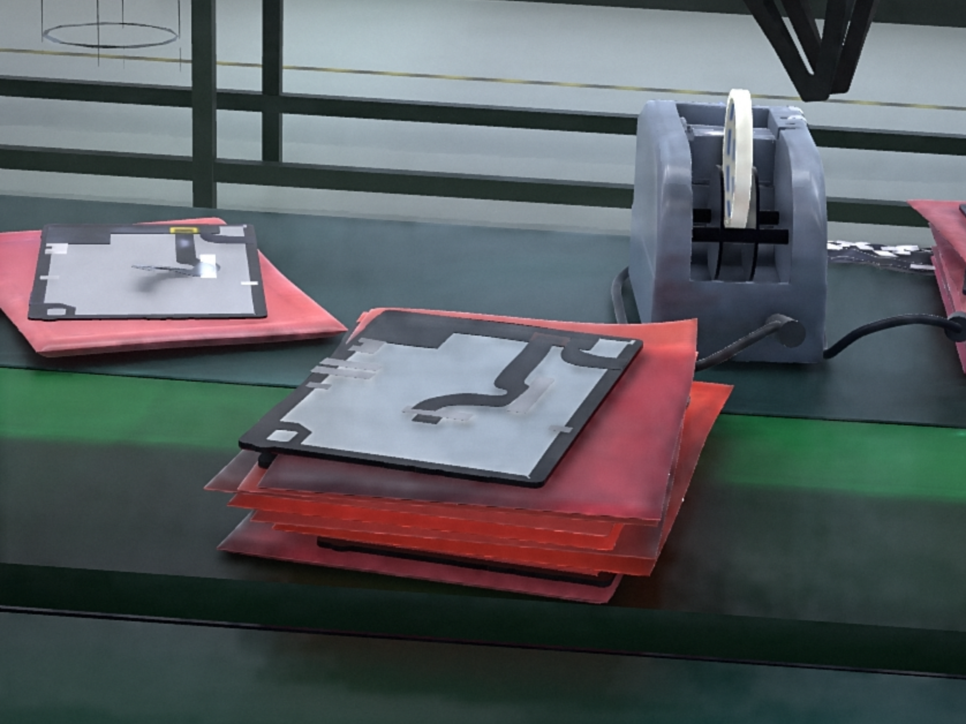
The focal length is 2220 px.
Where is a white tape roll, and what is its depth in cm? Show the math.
Pixel: (738, 118)
Opposite edges: (737, 89), (737, 227)
Apparent size = 227 − 89 = 138 px
Actual size ≈ 8.7 cm
Depth = focal length × actual size / apparent size = 2220 × 8.7 / 138 = 140.0 cm
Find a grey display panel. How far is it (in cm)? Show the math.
Pixel: (156, 266)
Opposite edges: (36, 272), (261, 272)
Apparent size = 261 − 36 = 225 px
Actual size ≈ 15.2 cm
Depth = focal length × actual size / apparent size = 2220 × 15.2 / 225 = 150.0 cm
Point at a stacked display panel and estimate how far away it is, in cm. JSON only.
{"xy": [477, 412], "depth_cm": 111.7}
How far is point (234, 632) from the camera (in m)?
1.03
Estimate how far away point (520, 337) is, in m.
1.23
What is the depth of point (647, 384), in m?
1.18
